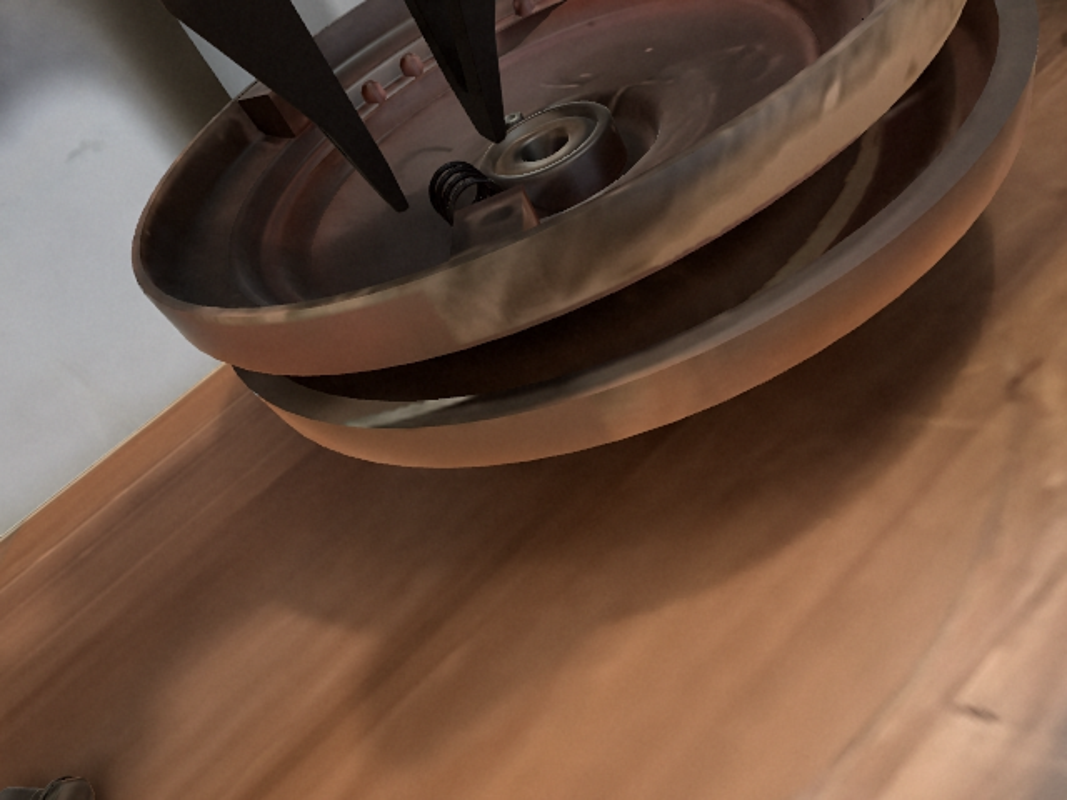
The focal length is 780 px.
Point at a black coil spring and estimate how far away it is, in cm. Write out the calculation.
Position in the image: (475, 177)
Edge pixels: (433, 206), (481, 171)
Apparent size = √((481 - 433)² + (206 - 171)²) = 59 px
Real size ≈ 1.7 cm
Distance = focal length × real size / apparent size = 780 × 1.7 / 59 = 22.5 cm
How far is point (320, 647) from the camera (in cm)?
19.4
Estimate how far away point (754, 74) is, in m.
0.21
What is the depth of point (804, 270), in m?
0.14
